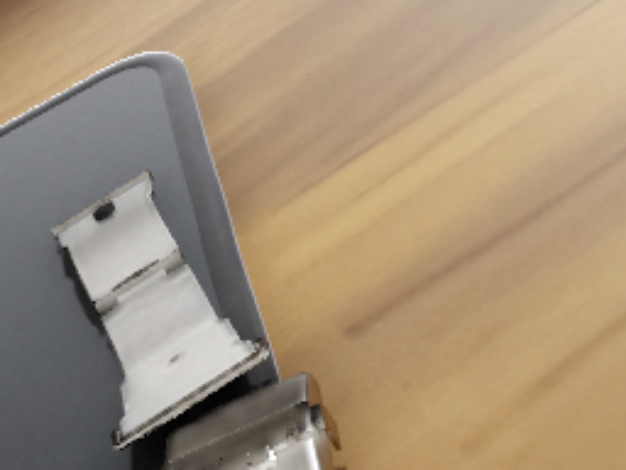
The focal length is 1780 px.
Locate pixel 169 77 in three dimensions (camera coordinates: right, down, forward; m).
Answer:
(-0.028, -0.030, 0.343)

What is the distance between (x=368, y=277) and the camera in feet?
0.86

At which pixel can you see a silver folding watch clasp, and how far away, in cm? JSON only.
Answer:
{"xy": [201, 358], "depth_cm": 25.3}

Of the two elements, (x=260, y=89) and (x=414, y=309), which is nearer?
(x=414, y=309)

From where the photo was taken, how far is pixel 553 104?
27.6cm

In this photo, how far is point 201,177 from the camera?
1.001 ft

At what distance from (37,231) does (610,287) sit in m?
0.12

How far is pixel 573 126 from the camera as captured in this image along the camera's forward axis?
26.9cm

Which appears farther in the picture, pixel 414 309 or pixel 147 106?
pixel 147 106

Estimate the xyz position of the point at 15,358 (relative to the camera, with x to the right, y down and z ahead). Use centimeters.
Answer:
(-4.8, 2.0, 28.8)

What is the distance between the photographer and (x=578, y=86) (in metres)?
0.28

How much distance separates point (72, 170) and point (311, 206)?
64mm

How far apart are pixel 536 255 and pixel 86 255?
0.267 ft

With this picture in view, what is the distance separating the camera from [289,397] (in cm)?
23.5

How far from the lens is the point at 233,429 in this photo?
0.23 metres

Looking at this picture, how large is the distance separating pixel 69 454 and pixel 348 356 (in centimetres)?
4.4

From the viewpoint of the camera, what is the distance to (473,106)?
0.29m
